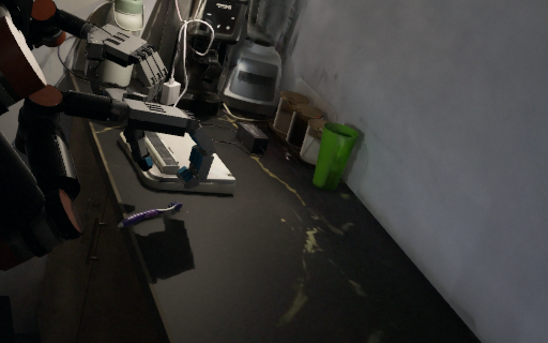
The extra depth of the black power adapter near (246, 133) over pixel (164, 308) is 79 centimeters.
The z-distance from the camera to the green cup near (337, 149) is 208 centimeters.
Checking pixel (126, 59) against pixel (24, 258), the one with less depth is pixel (24, 258).
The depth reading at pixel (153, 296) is 149 centimeters.
